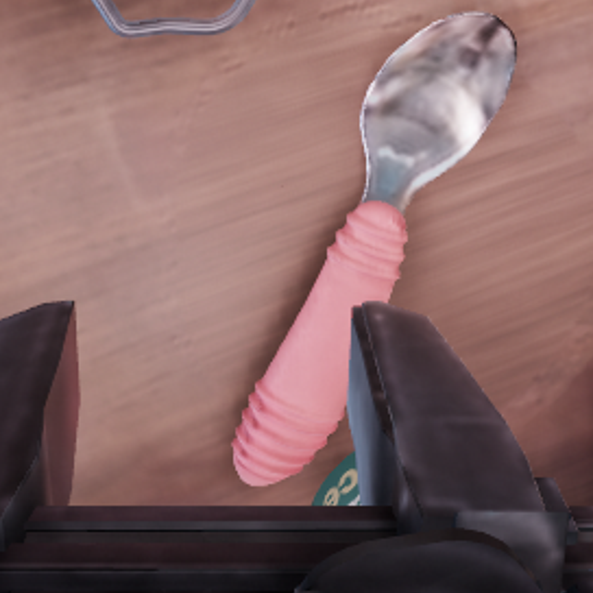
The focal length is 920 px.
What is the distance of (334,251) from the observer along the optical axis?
0.220 metres

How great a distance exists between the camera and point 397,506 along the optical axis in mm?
118

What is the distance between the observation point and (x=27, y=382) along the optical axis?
127 mm

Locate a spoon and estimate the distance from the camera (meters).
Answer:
(410, 97), 0.213 meters

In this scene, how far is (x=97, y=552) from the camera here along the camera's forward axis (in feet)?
0.367

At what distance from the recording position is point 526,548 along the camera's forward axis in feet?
0.358

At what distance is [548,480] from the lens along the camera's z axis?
123 mm

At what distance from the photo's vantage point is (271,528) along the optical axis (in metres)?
0.117

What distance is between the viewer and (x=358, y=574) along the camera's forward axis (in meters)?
0.102
